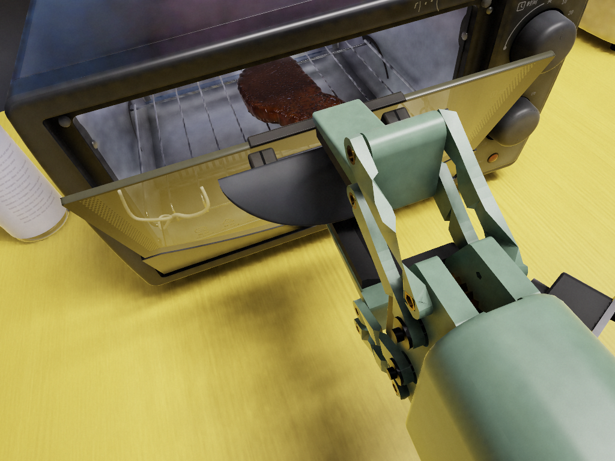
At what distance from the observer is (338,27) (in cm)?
21.0

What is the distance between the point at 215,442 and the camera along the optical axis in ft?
0.858

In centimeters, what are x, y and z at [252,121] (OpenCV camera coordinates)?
(-6.0, -11.8, 42.4)

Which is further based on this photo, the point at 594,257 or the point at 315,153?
the point at 594,257

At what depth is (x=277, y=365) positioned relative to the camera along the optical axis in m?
0.289

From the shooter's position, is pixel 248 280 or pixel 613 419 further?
pixel 248 280

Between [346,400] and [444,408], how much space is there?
189mm

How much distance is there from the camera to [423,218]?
0.359 metres

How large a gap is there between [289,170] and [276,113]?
0.148 m

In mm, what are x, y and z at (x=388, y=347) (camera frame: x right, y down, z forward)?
(32, 46, 155)

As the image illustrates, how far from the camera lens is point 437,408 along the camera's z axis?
3.98 inches

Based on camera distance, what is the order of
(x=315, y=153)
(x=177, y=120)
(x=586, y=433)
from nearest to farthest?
1. (x=586, y=433)
2. (x=315, y=153)
3. (x=177, y=120)

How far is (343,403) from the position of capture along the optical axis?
0.879 ft

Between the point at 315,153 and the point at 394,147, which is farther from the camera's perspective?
the point at 315,153

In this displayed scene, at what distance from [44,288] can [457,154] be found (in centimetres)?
38.1

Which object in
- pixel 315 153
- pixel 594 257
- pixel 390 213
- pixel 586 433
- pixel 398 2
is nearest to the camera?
pixel 586 433

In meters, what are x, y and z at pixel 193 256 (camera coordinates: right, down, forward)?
(-0.088, 0.020, 0.300)

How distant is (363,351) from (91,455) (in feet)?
0.655

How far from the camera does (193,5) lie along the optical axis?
227 millimetres

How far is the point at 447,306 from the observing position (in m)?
0.098

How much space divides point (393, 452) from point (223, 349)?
140mm

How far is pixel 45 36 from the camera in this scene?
22.3cm

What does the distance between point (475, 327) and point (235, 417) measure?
22.7cm
